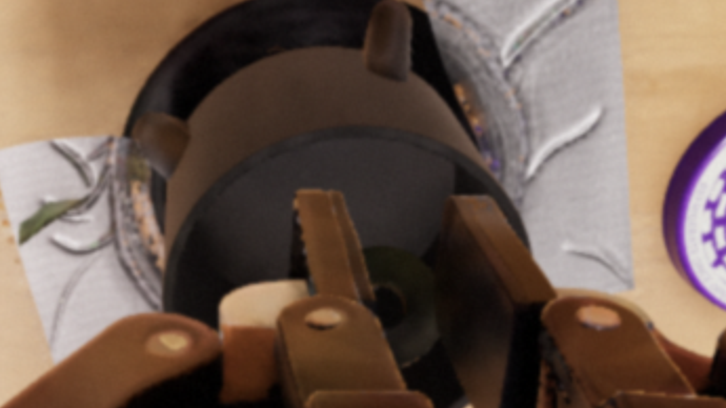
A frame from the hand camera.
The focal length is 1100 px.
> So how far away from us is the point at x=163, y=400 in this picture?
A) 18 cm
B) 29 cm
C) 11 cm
C
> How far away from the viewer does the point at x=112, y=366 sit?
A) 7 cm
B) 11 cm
B
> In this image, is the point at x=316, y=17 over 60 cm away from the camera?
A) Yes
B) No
B
